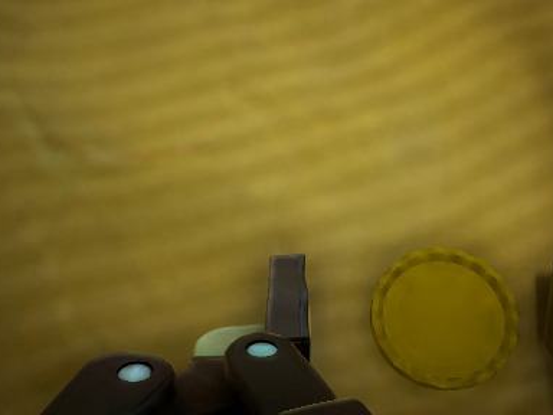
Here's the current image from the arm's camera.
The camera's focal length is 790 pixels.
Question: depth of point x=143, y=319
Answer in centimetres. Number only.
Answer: 16.4

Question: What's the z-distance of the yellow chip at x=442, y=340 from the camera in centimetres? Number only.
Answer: 16.9

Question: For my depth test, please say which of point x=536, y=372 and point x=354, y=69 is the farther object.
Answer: point x=354, y=69

